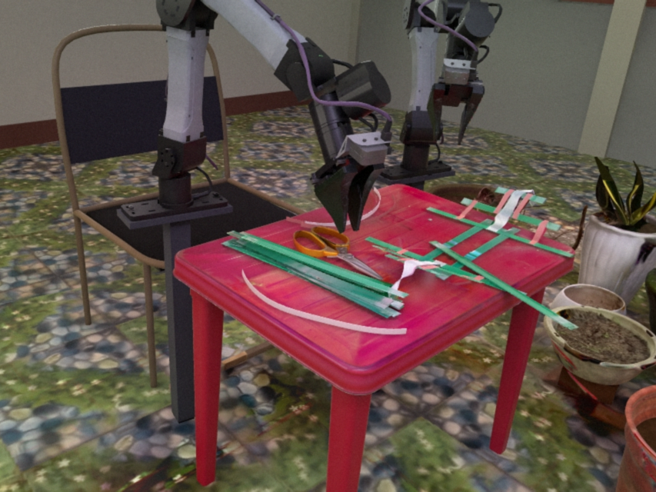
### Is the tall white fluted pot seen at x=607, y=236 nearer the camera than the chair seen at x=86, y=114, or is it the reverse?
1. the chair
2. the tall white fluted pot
1

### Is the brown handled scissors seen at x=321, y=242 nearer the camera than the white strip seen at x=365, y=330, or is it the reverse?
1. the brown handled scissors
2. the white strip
2

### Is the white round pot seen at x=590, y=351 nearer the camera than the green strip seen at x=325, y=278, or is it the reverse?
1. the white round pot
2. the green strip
2

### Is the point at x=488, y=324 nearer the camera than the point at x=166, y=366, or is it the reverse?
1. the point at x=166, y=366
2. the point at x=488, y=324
1

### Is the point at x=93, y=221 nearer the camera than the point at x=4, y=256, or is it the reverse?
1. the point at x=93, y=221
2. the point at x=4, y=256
1

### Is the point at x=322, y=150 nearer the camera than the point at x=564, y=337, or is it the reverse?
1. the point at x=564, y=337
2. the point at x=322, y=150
2

